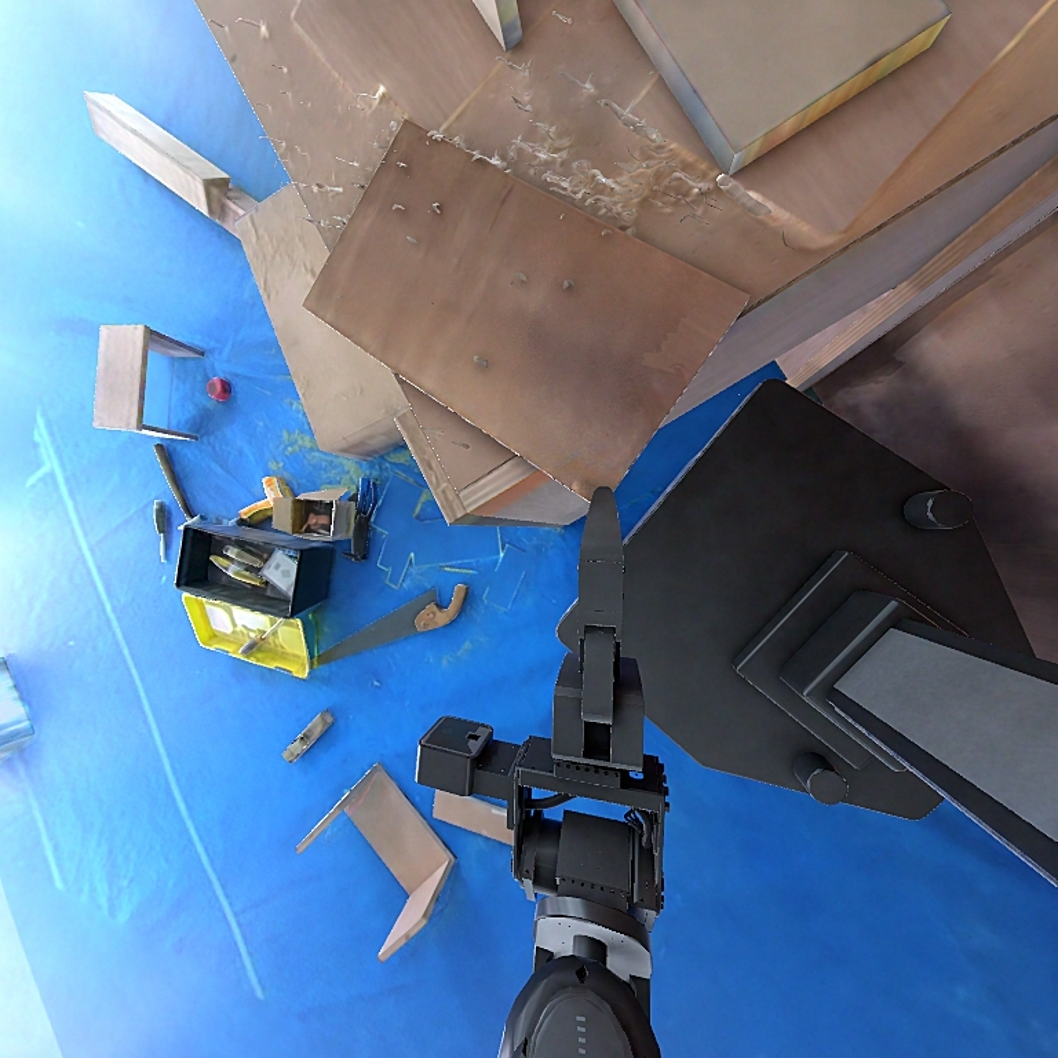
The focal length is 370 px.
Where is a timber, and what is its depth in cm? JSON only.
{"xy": [212, 181], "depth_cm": 112.9}
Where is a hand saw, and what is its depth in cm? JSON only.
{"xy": [402, 620], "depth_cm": 107.6}
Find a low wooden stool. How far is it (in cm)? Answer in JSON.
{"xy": [119, 412], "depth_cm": 109.6}
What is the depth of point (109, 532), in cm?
132.8
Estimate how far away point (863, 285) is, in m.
0.341
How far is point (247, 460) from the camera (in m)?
1.200
